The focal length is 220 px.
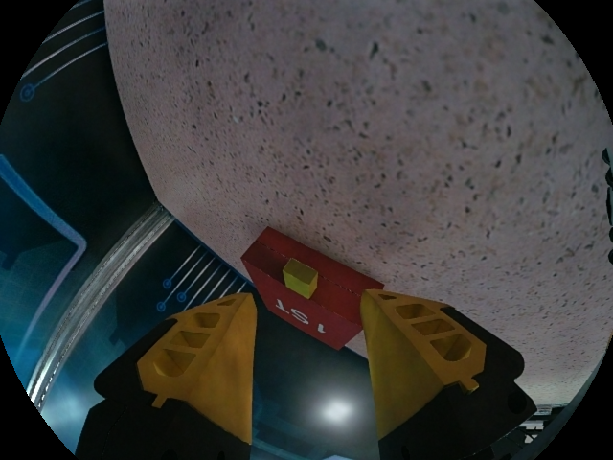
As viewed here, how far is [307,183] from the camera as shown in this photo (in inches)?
3.95

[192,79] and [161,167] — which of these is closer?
[192,79]

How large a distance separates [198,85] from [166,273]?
35.4cm

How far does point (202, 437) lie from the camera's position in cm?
3.0

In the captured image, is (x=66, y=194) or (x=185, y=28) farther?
(x=66, y=194)

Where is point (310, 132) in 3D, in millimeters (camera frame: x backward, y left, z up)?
(-79, -2, 37)

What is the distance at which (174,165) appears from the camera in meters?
0.172

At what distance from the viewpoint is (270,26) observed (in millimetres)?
51

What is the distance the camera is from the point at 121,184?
0.813ft

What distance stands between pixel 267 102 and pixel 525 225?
106mm

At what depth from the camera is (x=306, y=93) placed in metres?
0.066

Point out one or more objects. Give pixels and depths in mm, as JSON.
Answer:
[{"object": "red case", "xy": [281, 283], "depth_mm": 127}]

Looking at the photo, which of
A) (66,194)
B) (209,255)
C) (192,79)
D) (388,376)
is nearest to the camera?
(388,376)

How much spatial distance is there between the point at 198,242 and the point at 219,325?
1.206 ft

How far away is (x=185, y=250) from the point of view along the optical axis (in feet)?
1.212

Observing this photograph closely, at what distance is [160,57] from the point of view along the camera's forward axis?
0.081 m

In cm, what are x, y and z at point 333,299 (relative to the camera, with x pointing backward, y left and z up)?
(-12.0, -1.5, -3.9)

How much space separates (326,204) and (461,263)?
6.8 centimetres
